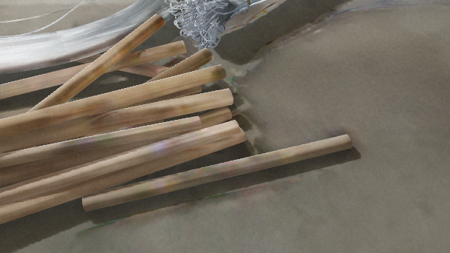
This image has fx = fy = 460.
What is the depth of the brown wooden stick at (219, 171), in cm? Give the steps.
True span ~ 23.3 cm
Opposite edges: (82, 203), (351, 141)
Apparent span = sqrt((351 - 82)**2 + (203 - 141)**2) = 276 px
Depth = focal length * true span / apparent span = 460 * 23.3 / 276 = 38.8 cm
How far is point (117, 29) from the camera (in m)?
0.483
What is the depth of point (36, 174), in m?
0.362
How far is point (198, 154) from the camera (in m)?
0.402
